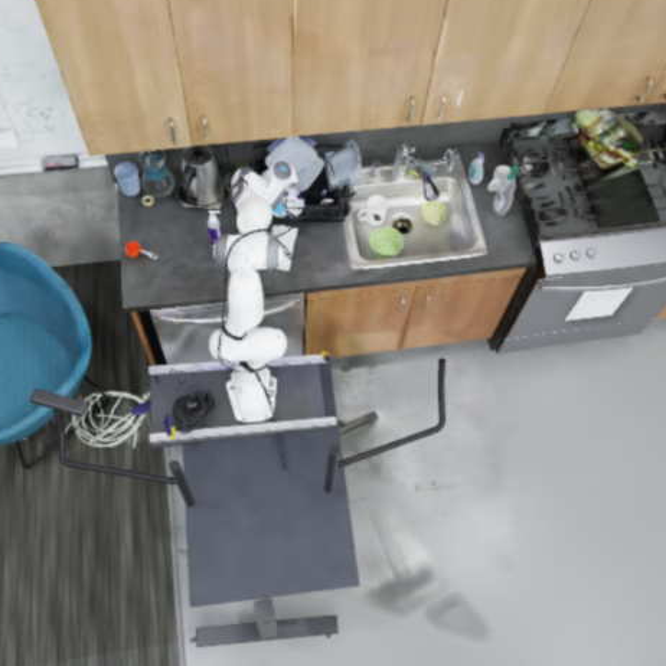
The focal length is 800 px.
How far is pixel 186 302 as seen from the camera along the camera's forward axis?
304.4cm

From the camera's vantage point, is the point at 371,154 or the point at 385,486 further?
the point at 385,486

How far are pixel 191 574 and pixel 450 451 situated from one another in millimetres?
1478

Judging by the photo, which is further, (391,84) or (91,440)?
(91,440)

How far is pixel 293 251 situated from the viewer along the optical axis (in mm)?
3159

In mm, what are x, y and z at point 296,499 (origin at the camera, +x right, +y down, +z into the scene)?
(-129, 586, 2820)

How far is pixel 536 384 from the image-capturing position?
12.801 feet

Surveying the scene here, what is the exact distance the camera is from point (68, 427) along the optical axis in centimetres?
368.5

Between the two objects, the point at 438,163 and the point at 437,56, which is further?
the point at 438,163

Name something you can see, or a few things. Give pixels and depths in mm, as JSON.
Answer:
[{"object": "cabinet door", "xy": [227, 39], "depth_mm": 2344}]

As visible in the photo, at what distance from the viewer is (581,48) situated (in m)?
2.608

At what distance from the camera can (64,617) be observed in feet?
10.914

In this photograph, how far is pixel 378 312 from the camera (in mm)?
3424

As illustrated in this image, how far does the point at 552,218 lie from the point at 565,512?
53.37 inches

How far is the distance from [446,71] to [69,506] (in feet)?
7.887

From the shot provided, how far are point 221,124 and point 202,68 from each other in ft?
0.843

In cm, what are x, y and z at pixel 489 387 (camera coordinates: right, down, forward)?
(76.0, 26.3, 388.3)

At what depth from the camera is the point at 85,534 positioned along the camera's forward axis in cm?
348.2
